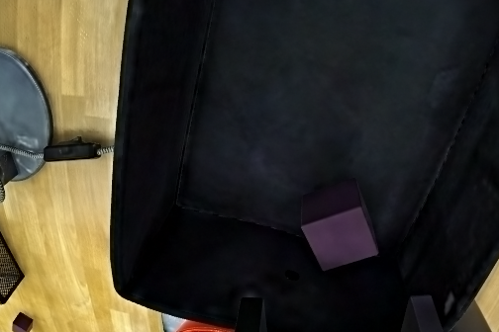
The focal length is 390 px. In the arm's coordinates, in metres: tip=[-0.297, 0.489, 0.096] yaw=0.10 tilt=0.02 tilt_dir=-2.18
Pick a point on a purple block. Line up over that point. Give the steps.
Purple block: pixel (341, 215)
Spot straight below the gripper: (331, 256)
Offset right in the picture ~ 0.003 m
Offset up in the picture ~ 0.020 m
Picture right, in the arm's axes = (cos(yaw), sin(yaw)) = (cos(0.10), sin(0.10)) = (0.995, 0.100)
Picture up, in the arm's axes = (-sin(yaw), cos(yaw)) = (-0.100, 0.995)
Move = offset right * picture right + offset up * picture up = 0.003 * (0.995, 0.100) + 0.020 * (-0.100, 0.995) = (0.001, 0.020) m
New position = tip + move = (-0.297, 0.489) + (0.001, 0.020) = (-0.296, 0.509) m
Length of the move = sqrt(0.001**2 + 0.020**2) = 0.02002 m
Lined up before moving (within 0.02 m)? 0.02002 >= 0.02, so no
